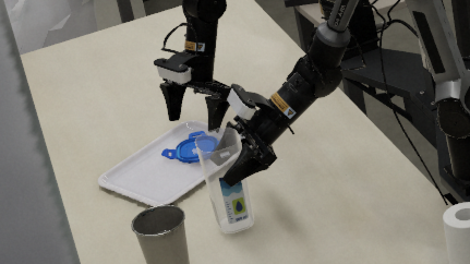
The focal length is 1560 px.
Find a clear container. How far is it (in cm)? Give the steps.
Pixel: (217, 148)
Edge pixels: (213, 129), (247, 227)
Size in the image = sqrt((247 - 213)^2 + (227 - 129)^2) = 104 px
Physical size: about 17.7 cm
Distance from the camera = focal length * physical size / size in the image = 1560 * 17.7 / 104 = 265.5 cm
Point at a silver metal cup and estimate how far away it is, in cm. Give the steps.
Pixel: (159, 244)
Edge pixels: (137, 237), (185, 233)
Size in the image = sqrt((185 - 137)^2 + (237 - 233)^2) = 48 px
Physical size: about 7.7 cm
Distance from the camera = focal length * physical size / size in the image = 1560 * 7.7 / 48 = 250.2 cm
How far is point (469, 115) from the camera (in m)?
2.479
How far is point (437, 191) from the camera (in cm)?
266.2
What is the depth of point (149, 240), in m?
2.471
